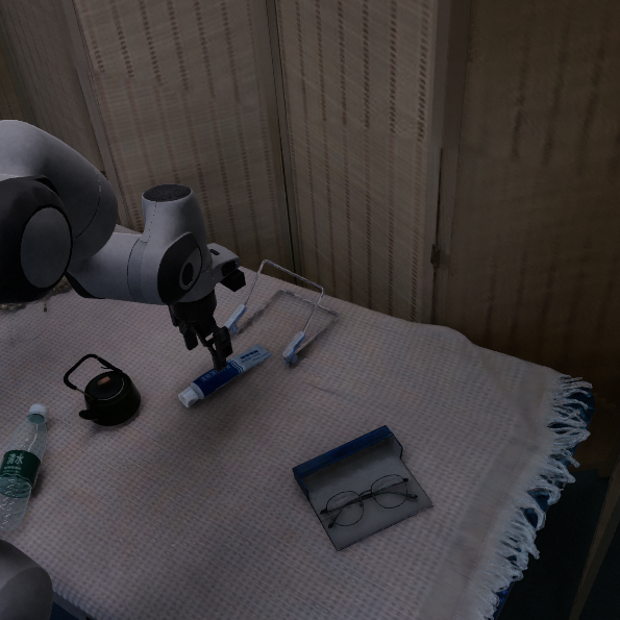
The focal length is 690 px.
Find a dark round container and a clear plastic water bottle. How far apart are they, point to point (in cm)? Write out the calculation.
Dark round container: at (116, 404), depth ≈ 119.3 cm
Clear plastic water bottle: at (14, 486), depth ≈ 108.5 cm
Offset across the image ≈ 17.9 cm
Depth offset = 119.3 - 108.5 = 10.8 cm
Distance = √(offset across the image² + depth offset²) = √(17.9² + 10.8²) = 20.9 cm
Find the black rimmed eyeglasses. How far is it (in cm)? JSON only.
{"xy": [338, 507], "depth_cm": 102.9}
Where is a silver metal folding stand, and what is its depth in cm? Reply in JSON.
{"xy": [232, 329], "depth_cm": 134.5}
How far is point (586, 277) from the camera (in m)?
1.372
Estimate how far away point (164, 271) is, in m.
0.929
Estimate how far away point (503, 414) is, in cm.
113.6
